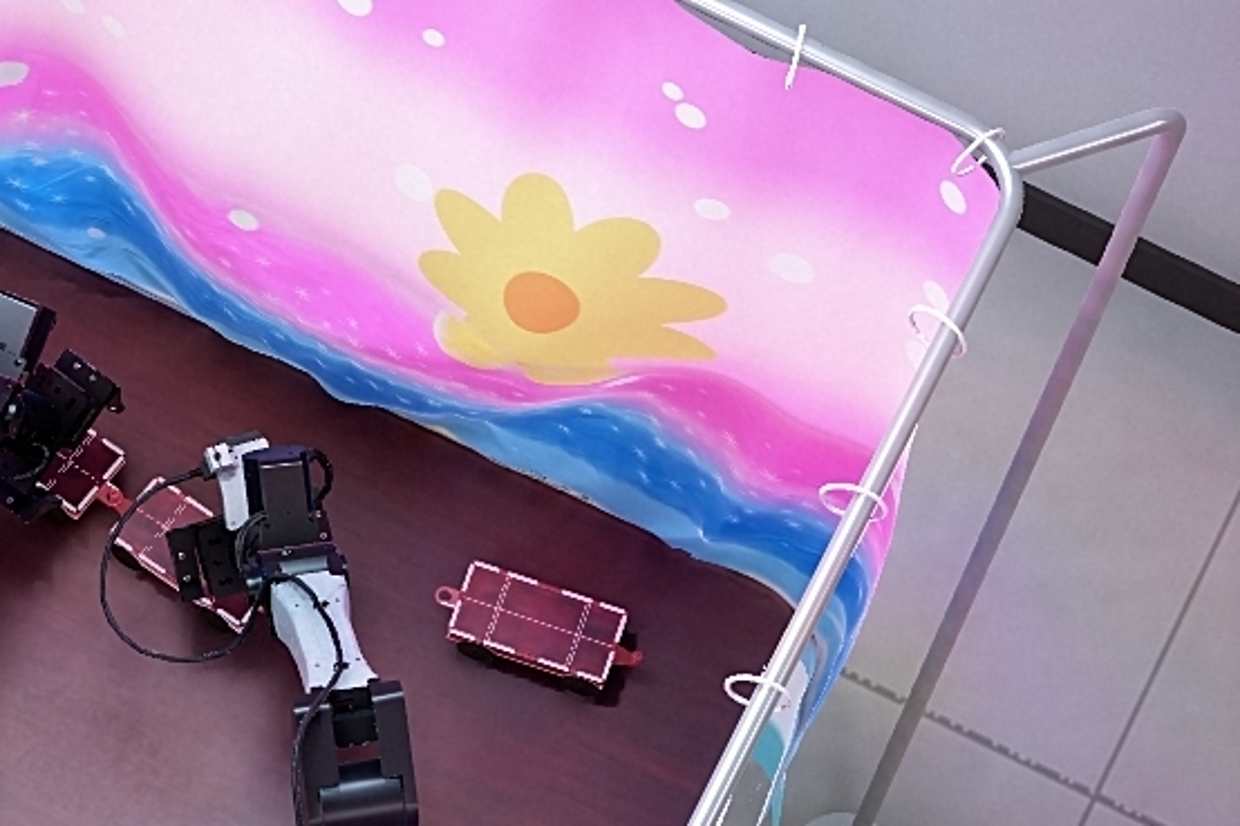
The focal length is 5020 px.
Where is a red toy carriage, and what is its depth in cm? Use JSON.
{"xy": [529, 621], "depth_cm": 452.8}
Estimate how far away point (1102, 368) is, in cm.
557.4
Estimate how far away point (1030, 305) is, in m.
5.597
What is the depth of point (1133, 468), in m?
5.527
